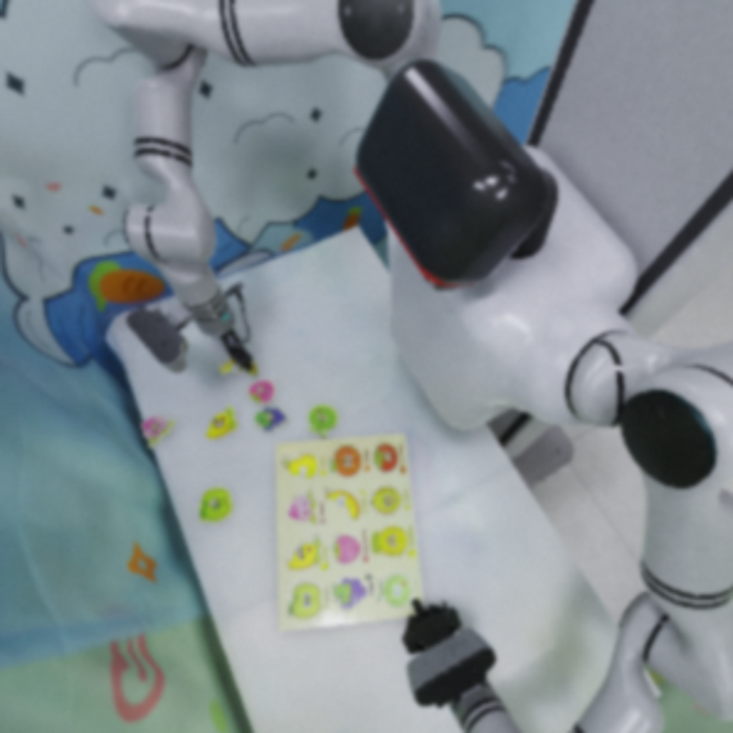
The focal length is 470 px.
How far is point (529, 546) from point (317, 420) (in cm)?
42.0

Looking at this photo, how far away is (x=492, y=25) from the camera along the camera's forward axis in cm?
85.7

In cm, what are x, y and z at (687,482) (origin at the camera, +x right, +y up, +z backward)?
(21.2, -8.1, -27.8)

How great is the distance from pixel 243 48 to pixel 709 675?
721 millimetres

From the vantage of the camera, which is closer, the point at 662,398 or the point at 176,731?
the point at 662,398

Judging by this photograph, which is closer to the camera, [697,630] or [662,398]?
[662,398]

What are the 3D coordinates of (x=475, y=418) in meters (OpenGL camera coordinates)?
(0.145, -0.078, -0.564)

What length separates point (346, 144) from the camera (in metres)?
0.92

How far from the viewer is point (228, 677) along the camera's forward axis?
26.91 inches

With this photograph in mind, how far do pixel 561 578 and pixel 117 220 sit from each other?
921 millimetres

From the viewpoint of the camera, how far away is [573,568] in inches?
27.51

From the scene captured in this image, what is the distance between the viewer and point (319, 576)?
70.0 cm

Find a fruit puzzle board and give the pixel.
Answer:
[319,509]

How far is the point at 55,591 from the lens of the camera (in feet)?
1.43

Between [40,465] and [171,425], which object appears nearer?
[40,465]

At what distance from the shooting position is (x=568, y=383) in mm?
377

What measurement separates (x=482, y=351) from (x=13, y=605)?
446 millimetres

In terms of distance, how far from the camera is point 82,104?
0.68 meters
